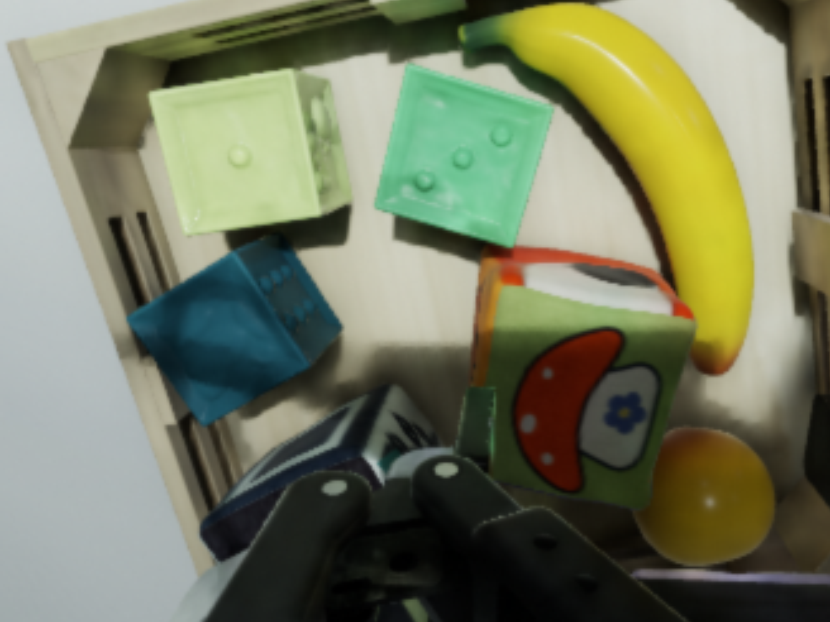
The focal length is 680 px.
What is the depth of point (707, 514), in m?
0.28
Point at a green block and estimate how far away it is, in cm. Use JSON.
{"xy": [451, 183], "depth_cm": 25.1}
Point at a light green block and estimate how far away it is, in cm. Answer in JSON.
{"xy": [254, 178], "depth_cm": 25.3}
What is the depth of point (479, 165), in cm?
24.8
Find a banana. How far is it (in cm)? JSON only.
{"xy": [697, 185], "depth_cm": 25.9}
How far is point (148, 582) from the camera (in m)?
0.37
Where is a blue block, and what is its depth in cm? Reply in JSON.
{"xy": [261, 319], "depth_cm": 26.7}
